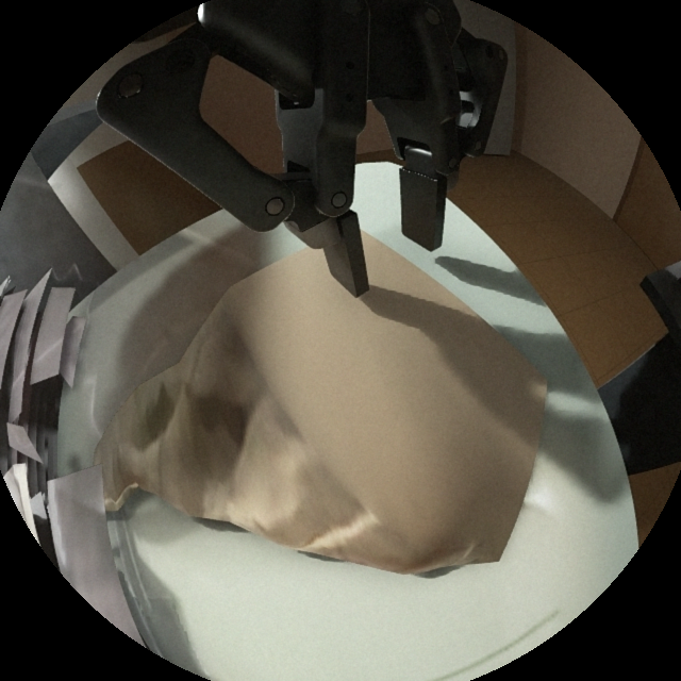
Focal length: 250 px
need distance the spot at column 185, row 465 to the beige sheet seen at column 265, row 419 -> Around 4.3 cm, point to point.
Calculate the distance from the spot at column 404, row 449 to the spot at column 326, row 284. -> Around 8.3 cm.
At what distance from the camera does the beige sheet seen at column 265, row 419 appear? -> The camera is 8.6 cm from the beige sheet seen at column 265, row 419.
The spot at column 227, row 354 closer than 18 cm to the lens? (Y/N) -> Y.
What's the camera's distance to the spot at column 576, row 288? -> It's about 89.1 cm away.
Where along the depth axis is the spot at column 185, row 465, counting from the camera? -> I'd estimate 8.1 cm.
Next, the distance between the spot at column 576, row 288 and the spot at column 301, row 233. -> 152.1 cm
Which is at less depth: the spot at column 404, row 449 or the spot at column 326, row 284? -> Going with the spot at column 404, row 449.
